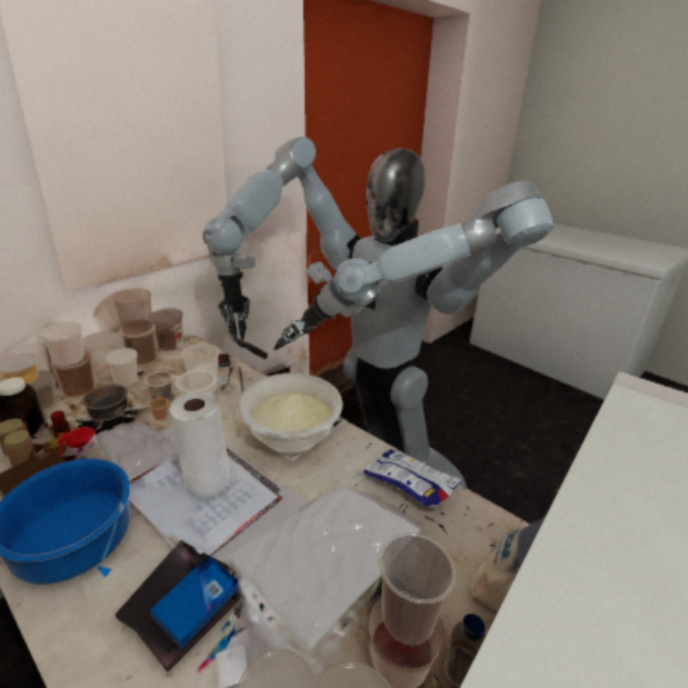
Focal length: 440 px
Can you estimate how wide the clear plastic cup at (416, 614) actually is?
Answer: About 10.0 centimeters.
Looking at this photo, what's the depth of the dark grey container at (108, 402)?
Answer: About 129.4 centimeters.
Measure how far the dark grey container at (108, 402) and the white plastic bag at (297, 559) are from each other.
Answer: About 76.8 centimeters.
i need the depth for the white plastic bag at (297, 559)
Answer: About 83.1 centimeters.
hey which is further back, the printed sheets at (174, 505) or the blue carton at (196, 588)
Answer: The printed sheets.
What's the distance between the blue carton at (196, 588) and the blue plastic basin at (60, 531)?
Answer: About 36.1 centimeters.
